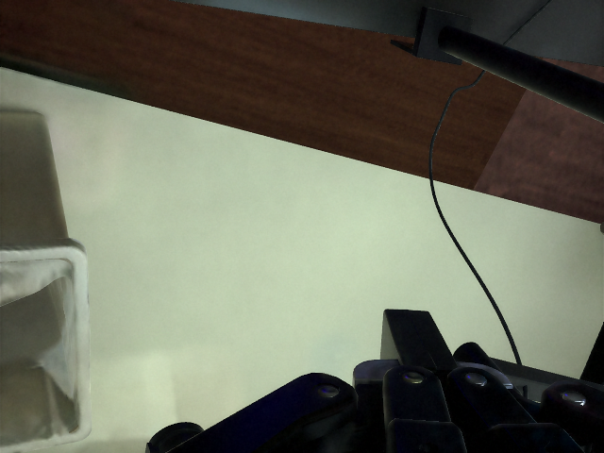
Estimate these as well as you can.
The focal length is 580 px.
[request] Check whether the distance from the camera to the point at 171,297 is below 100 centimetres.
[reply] Nope
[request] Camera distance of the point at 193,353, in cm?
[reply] About 189.5 centimetres
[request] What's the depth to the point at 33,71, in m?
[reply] About 1.302 metres
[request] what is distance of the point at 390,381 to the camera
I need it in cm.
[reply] About 11.8 centimetres
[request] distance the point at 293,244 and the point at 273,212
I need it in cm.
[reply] About 14.9 centimetres
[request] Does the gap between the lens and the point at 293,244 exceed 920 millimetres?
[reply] Yep
